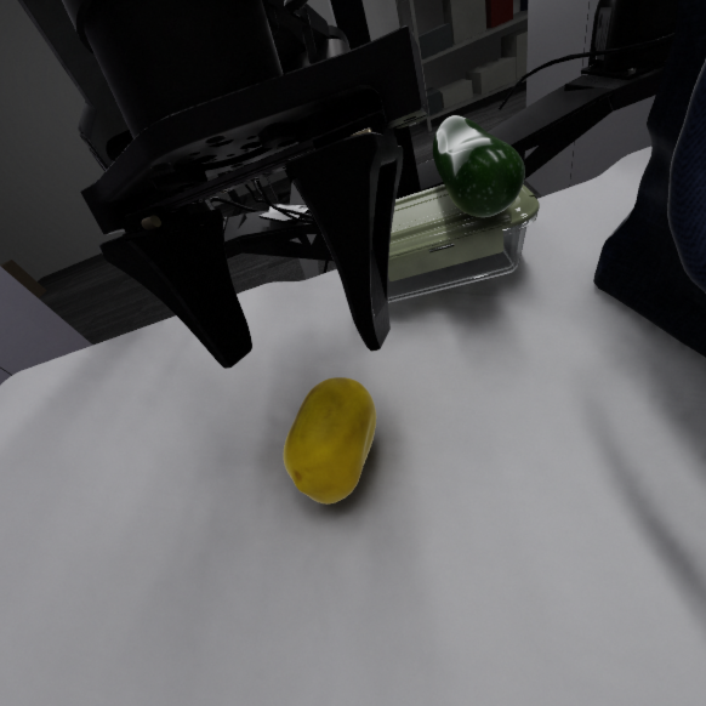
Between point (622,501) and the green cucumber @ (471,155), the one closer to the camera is point (622,501).
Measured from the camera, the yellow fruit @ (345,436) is 167 mm away.
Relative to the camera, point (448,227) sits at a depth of 238 mm.
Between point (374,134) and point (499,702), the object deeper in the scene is point (499,702).
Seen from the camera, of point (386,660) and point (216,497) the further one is point (216,497).
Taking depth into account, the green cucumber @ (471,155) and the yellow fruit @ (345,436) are 174 mm apart.
